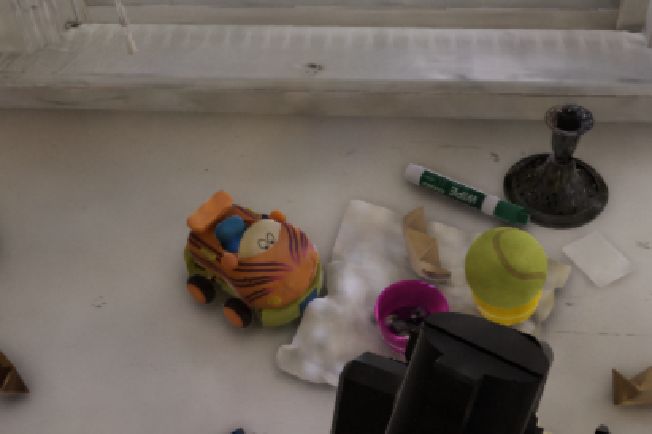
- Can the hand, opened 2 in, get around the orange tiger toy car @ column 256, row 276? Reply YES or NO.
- NO
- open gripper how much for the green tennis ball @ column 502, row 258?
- about 2.4 in
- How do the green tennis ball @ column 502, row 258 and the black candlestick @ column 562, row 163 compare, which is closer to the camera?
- the green tennis ball
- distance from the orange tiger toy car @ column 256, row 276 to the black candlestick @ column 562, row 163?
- about 11.6 in
